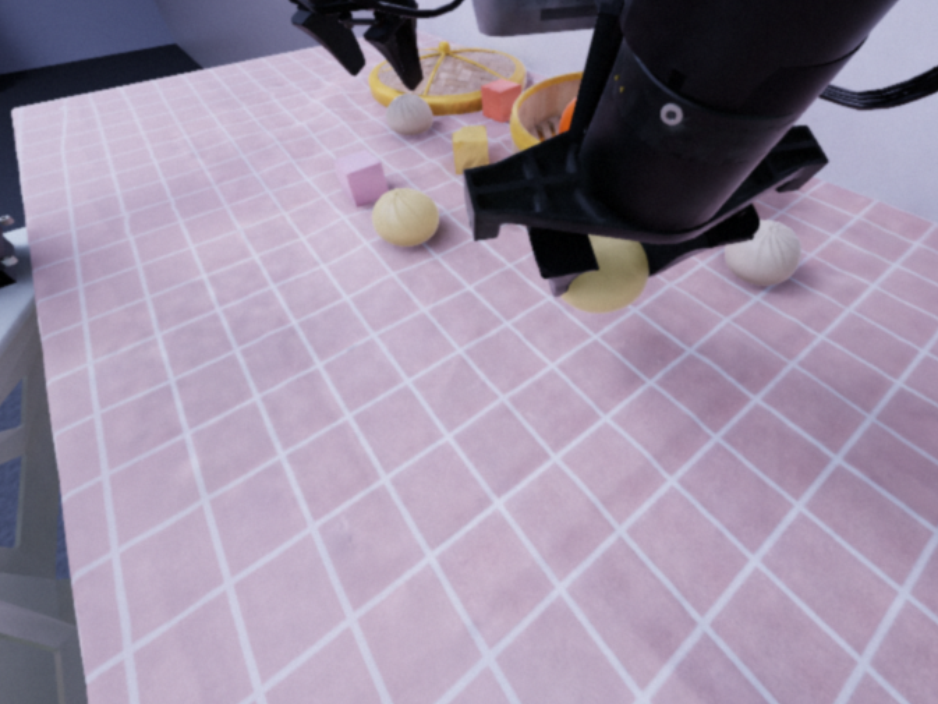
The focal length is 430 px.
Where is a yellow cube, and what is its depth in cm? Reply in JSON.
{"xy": [474, 152], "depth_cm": 42.2}
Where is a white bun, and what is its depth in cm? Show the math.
Position in the image: (413, 115)
Opposite edges: (386, 114), (432, 114)
Size in the image = 432 - 386 = 46 px
Actual size ~ 5.2 cm
Distance from the camera = focal length * actual size / size in the image = 430 * 5.2 / 46 = 48.6 cm
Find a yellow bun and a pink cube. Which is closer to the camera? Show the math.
Yellow bun: pixel (390, 215), depth ~ 33.7 cm
Pink cube: pixel (365, 177), depth ~ 38.6 cm
Depths: 33.7 < 38.6
Answer: yellow bun
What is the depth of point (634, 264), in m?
0.220
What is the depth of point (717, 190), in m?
0.133
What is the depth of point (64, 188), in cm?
43.0
